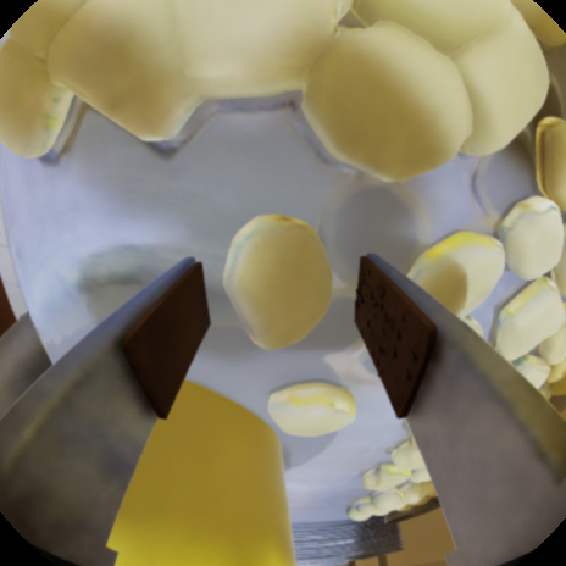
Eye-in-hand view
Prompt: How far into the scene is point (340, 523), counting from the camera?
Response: That's 39.6 centimeters.

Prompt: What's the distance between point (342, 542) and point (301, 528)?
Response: My estimate is 10.1 centimeters.

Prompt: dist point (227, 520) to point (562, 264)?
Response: The distance is about 20.5 centimeters.

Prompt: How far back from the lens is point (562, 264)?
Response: Looks like 7.7 centimeters.

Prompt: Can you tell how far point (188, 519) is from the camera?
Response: It's roughly 6.3 centimeters from the lens.

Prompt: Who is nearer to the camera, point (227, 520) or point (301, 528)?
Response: Point (227, 520).

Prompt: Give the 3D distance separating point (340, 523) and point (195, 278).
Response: About 66.6 centimeters.

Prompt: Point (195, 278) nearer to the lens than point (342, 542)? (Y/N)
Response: Y

